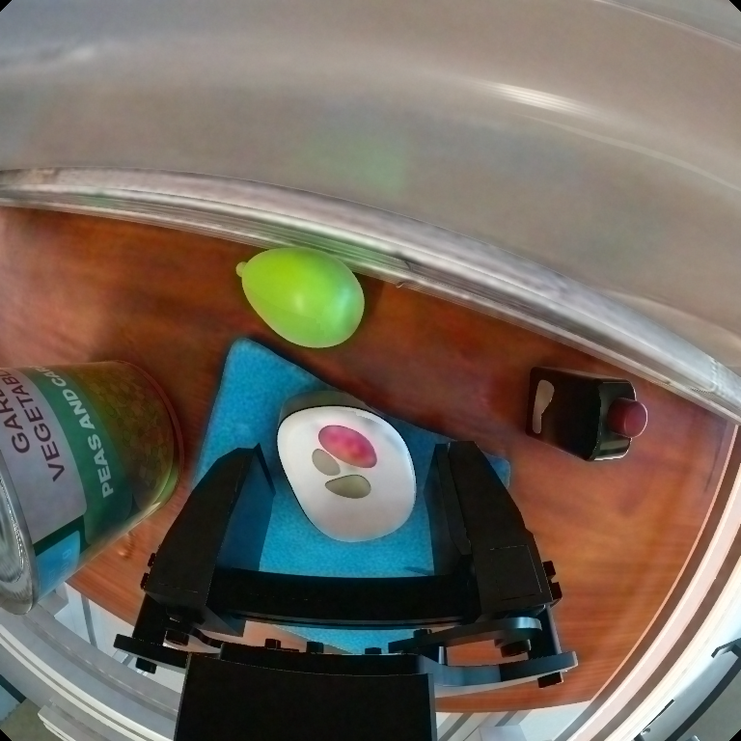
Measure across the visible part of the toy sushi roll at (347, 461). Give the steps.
Real size ~ 3.1 cm
Edges: (288, 482), (407, 442)
Size in the image = sqrt((407 - 288)**2 + (482 - 442)**2) = 126 px
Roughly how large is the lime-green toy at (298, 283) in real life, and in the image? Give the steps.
Real size ~ 3.1 cm
Edges: (282, 248), (329, 346)
Size in the image = sqrt((329 - 282)**2 + (346 - 248)**2) = 109 px
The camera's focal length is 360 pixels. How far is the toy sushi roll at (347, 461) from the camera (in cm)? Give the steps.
Distance = focal length * real size / size in the image = 360 * 3.1 / 126 = 8.9 cm
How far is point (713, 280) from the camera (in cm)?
4.2
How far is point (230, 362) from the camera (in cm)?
11.3
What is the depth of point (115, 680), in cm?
11.7
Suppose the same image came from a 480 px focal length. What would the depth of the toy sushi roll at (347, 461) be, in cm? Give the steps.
Distance = focal length * real size / size in the image = 480 * 3.1 / 126 = 11.8 cm
